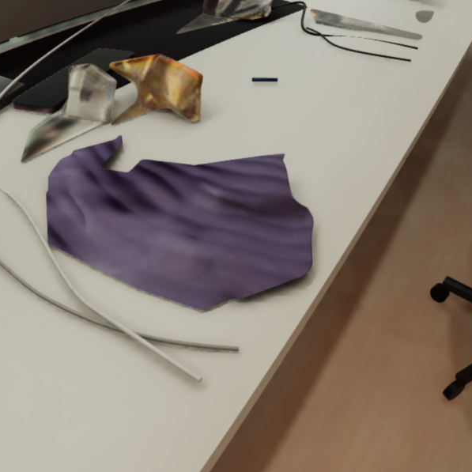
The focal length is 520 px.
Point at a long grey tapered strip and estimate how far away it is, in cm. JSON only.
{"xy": [319, 16], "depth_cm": 118.9}
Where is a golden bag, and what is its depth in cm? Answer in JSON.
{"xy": [163, 88], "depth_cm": 64.3}
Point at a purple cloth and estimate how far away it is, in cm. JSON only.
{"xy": [176, 209], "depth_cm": 47.8}
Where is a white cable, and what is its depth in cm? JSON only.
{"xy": [102, 315], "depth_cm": 37.2}
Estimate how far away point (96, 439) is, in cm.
29.7
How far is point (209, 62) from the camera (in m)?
0.836
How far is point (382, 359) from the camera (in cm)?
133.6
